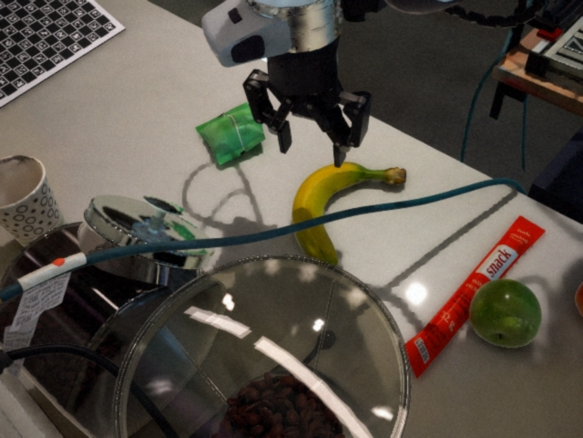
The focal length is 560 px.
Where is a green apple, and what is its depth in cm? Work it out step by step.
Position in the image: (518, 311)
Edge pixels: (500, 345), (511, 279)
Apparent span = sqrt((511 - 500)**2 + (345 - 279)**2) = 67 px
Actual span ~ 7.1 cm
Distance = focal length * actual span / apparent span = 560 * 7.1 / 67 = 59.3 cm
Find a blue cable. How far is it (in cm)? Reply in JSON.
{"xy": [276, 233], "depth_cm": 52.3}
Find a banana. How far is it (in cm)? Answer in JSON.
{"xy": [332, 176], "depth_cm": 74.2}
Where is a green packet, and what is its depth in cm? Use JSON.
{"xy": [243, 136], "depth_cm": 81.7}
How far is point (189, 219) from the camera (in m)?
0.757
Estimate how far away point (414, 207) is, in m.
0.737
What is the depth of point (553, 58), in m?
0.897
